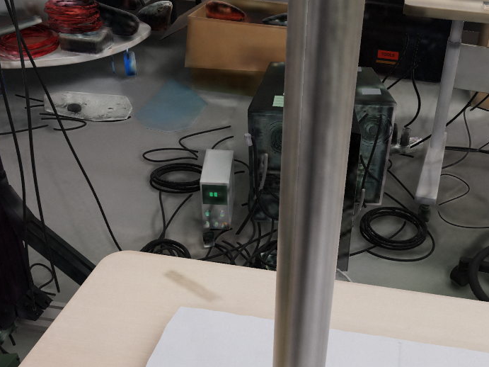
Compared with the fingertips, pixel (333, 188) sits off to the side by 1 cm right.
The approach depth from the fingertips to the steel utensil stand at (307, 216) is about 5 cm.
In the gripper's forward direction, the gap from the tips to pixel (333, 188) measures 5 cm.
